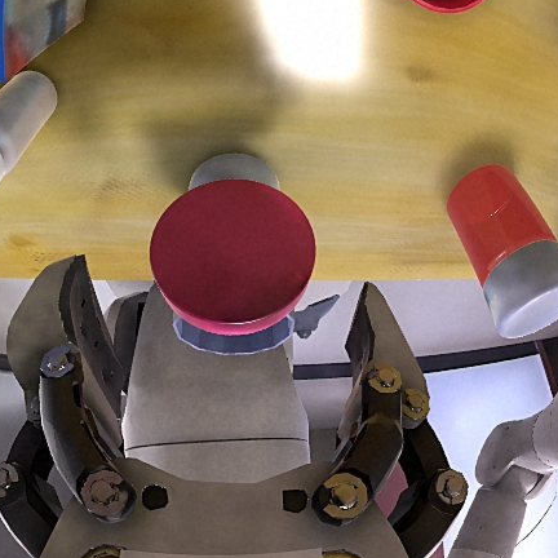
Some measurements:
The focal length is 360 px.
Okay, the red jar located at (497, 224) versus the small white bottle located at (34, 89): which one's closer to the camera?
small white bottle
Which has more distance from the camera: point (397, 63) or point (433, 438)?
point (397, 63)
closer to camera: point (87, 333) or point (534, 128)?
point (87, 333)
What distance is there between point (389, 328) and the small white bottle located at (34, 89)? (Unit: cm) Round it.
18
Tell which is farther away: point (150, 402) or point (433, 301).
point (433, 301)
